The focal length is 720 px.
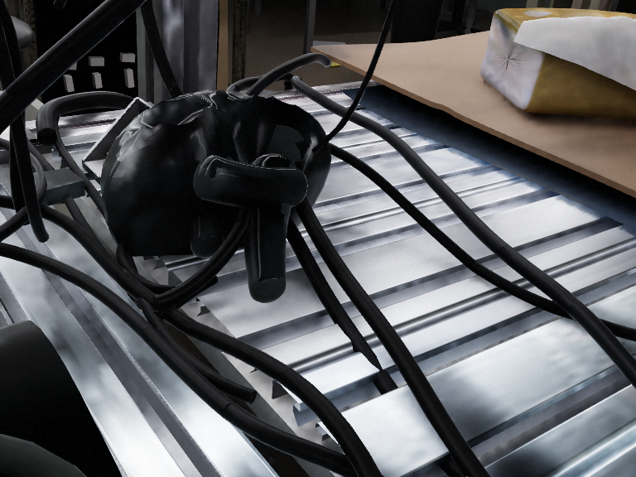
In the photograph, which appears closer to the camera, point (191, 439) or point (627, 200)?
point (191, 439)

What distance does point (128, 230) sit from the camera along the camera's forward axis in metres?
0.288

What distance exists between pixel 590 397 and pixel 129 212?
0.612ft

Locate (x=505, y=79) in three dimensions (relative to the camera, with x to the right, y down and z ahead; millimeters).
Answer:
(125, -106, 481)

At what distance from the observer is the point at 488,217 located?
1.200 ft

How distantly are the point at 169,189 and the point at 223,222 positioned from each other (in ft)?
0.087

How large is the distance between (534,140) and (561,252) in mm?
109

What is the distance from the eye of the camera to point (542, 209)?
38.1 centimetres

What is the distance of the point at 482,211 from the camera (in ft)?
1.264

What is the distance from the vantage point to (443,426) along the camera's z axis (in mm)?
221

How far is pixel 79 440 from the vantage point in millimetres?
142

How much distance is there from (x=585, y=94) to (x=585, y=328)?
0.229m

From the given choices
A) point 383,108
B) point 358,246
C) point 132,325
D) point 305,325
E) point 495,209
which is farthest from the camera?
point 383,108

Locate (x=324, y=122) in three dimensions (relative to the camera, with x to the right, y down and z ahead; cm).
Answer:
(0.4, -7.6, 47.2)

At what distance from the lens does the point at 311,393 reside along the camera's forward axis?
21.3cm

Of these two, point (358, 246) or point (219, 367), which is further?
point (358, 246)

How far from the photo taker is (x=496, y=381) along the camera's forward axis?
248 mm
